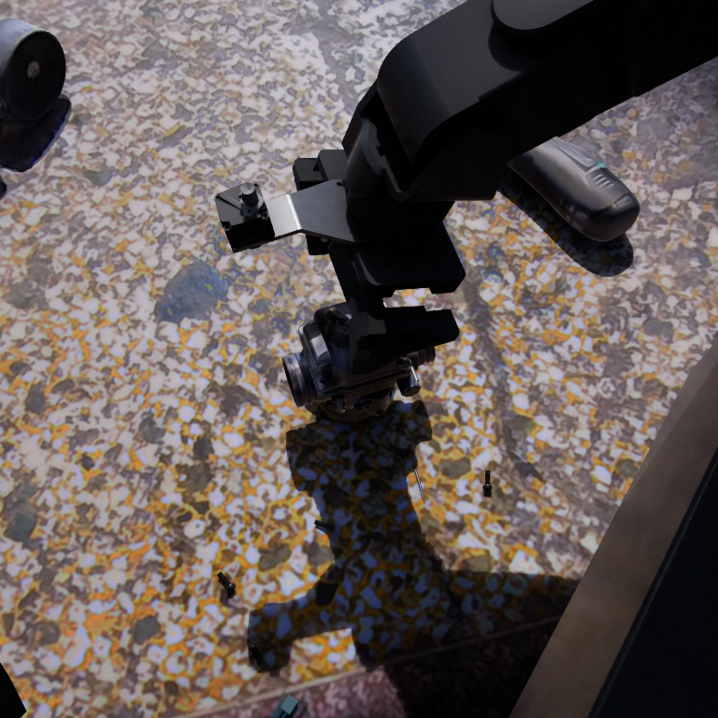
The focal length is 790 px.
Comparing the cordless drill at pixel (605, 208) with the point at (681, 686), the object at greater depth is the cordless drill at pixel (605, 208).
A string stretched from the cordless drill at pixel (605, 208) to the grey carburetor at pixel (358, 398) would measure two hundred seventy-nine millimetres.
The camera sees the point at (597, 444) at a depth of six hundred nineteen millimetres.
